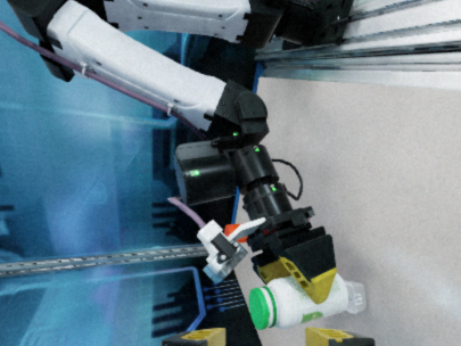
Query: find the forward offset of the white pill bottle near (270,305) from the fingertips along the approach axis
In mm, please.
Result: Roughly 41 mm.
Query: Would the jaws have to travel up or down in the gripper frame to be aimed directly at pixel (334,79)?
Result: Up.
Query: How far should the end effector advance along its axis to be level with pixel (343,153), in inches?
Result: Roughly 7.1 in.
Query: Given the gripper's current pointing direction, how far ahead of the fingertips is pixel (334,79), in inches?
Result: Roughly 8.7 in.
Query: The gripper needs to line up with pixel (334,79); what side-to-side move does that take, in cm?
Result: 13.1 cm to the right.
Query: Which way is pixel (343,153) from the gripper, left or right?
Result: Right.
